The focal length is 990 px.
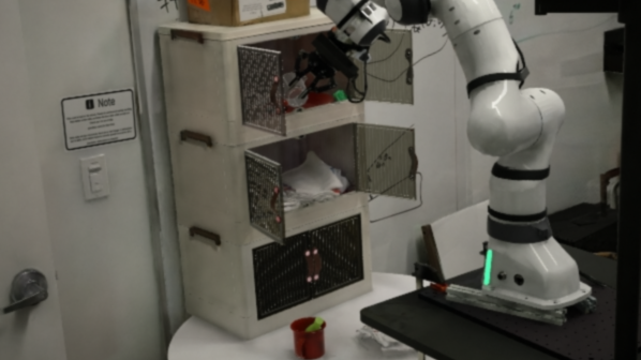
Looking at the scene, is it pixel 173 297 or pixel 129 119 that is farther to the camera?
pixel 173 297

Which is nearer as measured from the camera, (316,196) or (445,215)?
(316,196)

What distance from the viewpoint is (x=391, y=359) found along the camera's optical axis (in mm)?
2482

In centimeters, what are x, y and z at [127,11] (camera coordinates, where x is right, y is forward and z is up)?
(-50.6, 258.8, 44.2)

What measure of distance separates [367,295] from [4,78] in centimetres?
120.9

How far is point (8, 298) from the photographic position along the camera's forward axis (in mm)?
2339

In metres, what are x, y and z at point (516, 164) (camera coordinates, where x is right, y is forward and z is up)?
(0.384, 1.935, 0.030)

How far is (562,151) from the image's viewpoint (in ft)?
12.84

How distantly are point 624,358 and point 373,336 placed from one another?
1057 mm

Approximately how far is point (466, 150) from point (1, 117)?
1.79 m

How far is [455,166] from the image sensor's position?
3.52 m

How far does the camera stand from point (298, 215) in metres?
2.67

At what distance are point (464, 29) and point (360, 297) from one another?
3.889 ft

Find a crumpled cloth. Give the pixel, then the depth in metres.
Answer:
[314, 177], 2.843 metres

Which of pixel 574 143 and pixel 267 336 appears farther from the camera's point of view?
pixel 574 143

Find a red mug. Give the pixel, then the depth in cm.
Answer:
(313, 342), 248.5 cm

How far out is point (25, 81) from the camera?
89.66 inches

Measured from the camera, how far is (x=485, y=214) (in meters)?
3.60

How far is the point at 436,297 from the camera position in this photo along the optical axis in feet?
6.66
